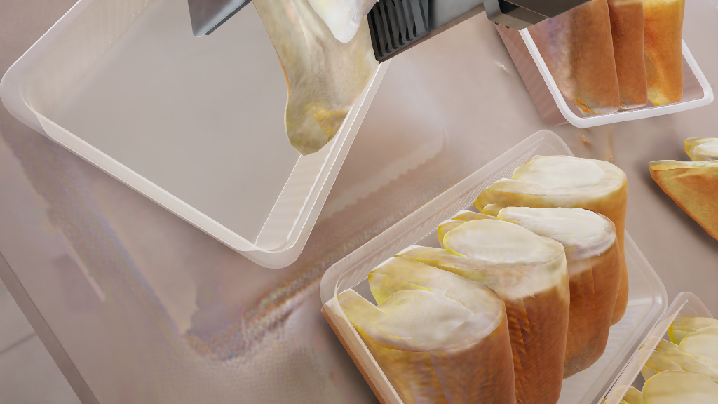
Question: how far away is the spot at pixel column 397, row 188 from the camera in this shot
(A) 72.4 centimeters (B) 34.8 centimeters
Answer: B

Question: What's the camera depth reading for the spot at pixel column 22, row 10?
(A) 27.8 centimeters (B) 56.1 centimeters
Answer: A

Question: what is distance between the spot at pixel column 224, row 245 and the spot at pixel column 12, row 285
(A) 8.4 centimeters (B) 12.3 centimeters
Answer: A

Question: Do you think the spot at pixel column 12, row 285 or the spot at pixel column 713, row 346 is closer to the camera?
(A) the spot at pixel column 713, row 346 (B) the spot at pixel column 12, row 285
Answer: B

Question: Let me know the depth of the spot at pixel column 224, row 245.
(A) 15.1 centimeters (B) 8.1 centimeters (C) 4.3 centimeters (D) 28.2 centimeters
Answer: D

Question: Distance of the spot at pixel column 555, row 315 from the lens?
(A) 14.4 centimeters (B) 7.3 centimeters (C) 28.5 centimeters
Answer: C

